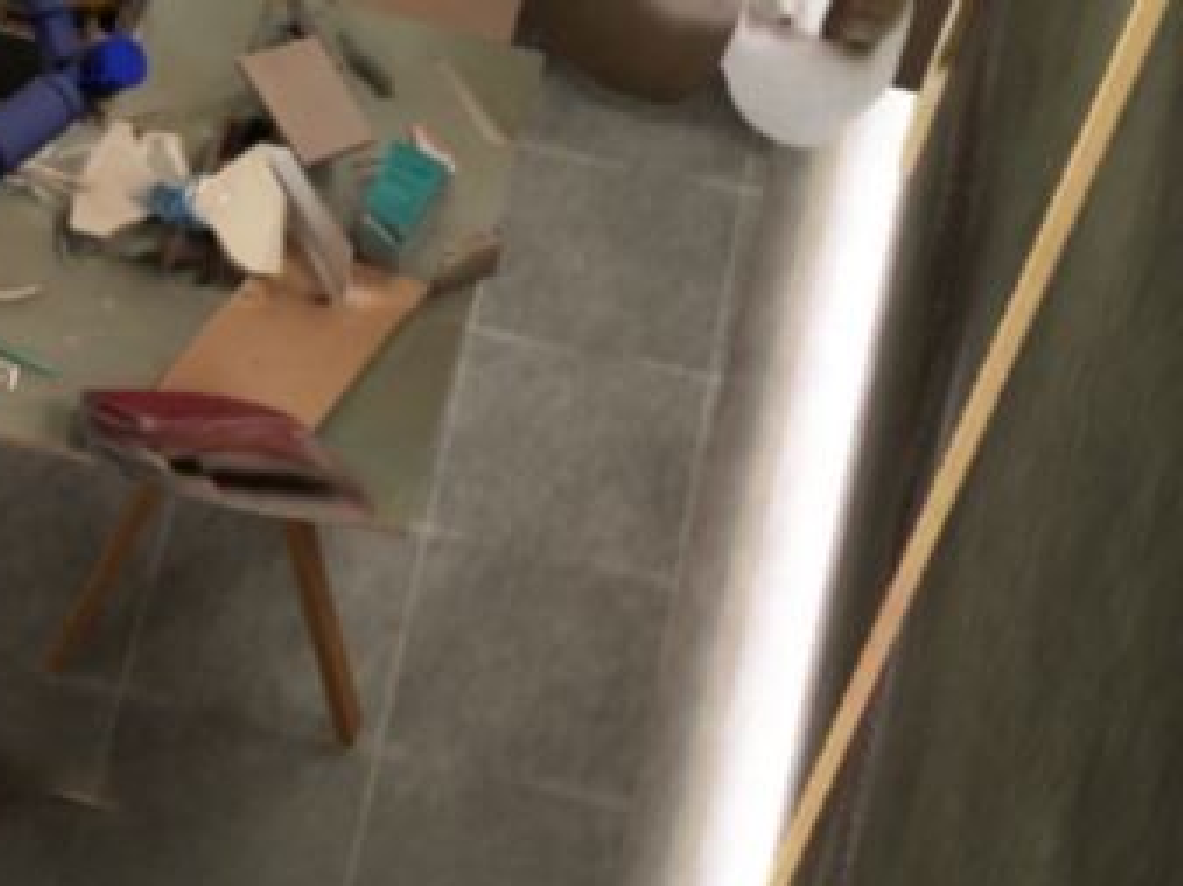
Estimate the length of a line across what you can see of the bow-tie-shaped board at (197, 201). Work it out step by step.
True size: about 25.7 cm
Edge pixels: (91, 186), (282, 214)
Size in pixels = sqrt((282 - 91)^2 + (214 - 186)^2) = 193 px
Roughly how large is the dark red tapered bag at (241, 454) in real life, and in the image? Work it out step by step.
True size: about 36.2 cm
Edge pixels: (84, 415), (360, 484)
Size in pixels = sqrt((360 - 84)^2 + (484 - 415)^2) = 284 px
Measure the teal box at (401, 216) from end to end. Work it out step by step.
True size: about 16.7 cm
Edge pixels: (379, 269), (428, 154)
Size in pixels = sqrt((428 - 379)^2 + (269 - 154)^2) = 125 px
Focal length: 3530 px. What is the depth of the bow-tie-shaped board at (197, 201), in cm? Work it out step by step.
Distance from the camera = focal length * true size / size in pixels = 3530 * 25.7 / 193 = 470.1 cm
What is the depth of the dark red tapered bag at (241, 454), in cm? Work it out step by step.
Distance from the camera = focal length * true size / size in pixels = 3530 * 36.2 / 284 = 450.0 cm
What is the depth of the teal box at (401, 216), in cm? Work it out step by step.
Distance from the camera = focal length * true size / size in pixels = 3530 * 16.7 / 125 = 471.6 cm
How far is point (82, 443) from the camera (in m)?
4.51
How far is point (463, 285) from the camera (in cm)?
468.2
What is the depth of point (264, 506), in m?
4.47
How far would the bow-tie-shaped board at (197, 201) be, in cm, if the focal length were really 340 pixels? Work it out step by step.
Distance from the camera = focal length * true size / size in pixels = 340 * 25.7 / 193 = 45.3 cm
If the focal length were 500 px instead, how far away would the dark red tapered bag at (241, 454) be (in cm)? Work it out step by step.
Distance from the camera = focal length * true size / size in pixels = 500 * 36.2 / 284 = 63.7 cm
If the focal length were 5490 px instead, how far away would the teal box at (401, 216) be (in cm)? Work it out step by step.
Distance from the camera = focal length * true size / size in pixels = 5490 * 16.7 / 125 = 733.5 cm
